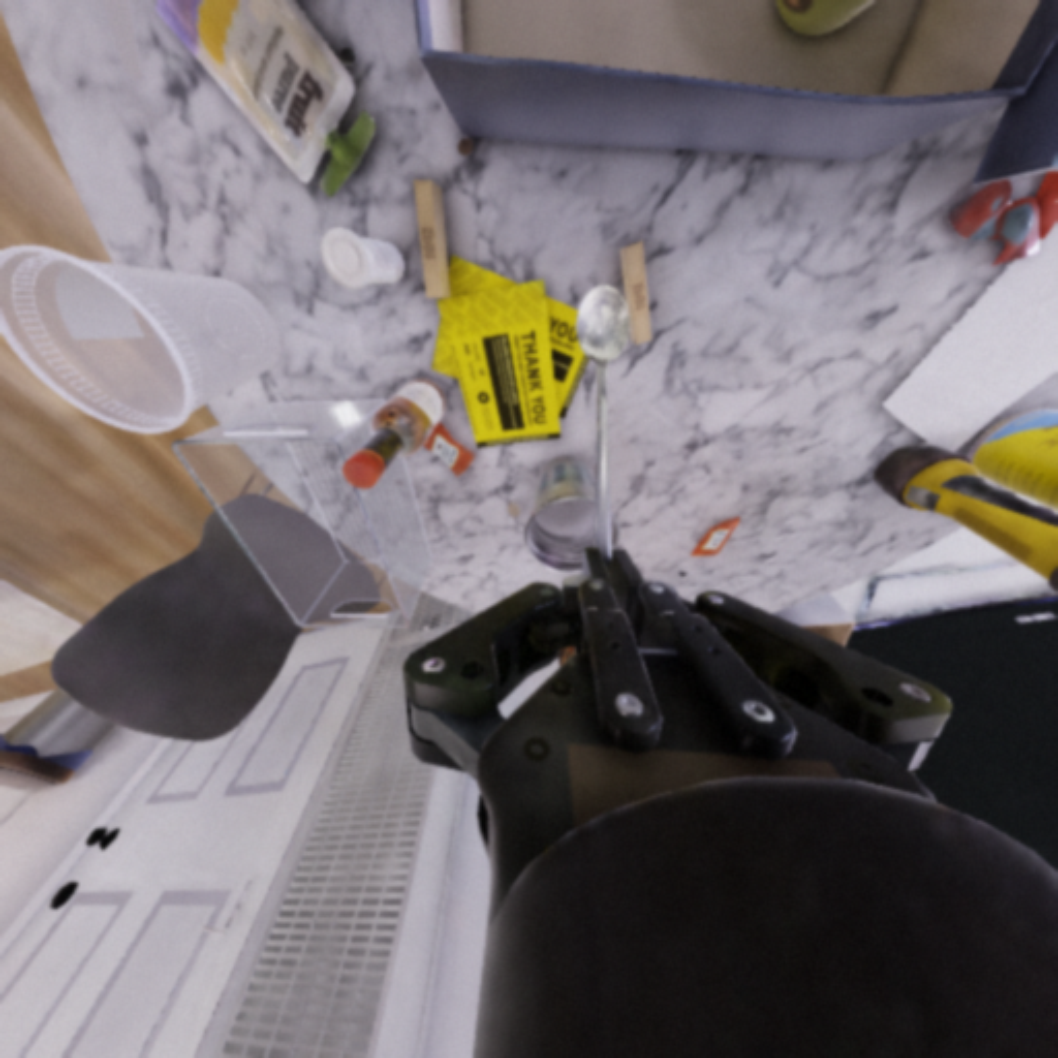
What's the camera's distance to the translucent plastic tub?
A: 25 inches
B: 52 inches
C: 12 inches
C

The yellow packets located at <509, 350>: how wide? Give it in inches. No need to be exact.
4 inches

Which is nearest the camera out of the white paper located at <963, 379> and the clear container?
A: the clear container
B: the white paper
B

